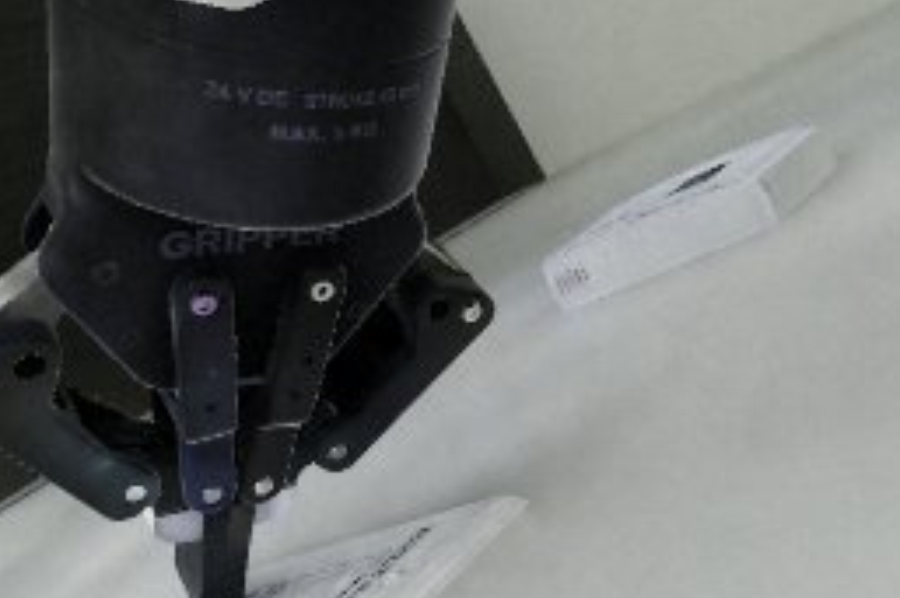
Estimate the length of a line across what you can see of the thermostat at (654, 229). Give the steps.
Physical size ~ 13.5 cm
Opposite edges: (546, 274), (832, 155)
Size in the image = sqrt((832 - 546)**2 + (274 - 155)**2) = 310 px
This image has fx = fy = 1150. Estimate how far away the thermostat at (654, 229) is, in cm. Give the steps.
Depth = focal length * physical size / size in the image = 1150 * 13.5 / 310 = 50.1 cm
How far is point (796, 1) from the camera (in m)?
1.753
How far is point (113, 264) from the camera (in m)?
0.222
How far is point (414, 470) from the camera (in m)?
0.367
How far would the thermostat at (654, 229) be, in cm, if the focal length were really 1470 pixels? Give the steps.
Depth = focal length * physical size / size in the image = 1470 * 13.5 / 310 = 64.0 cm
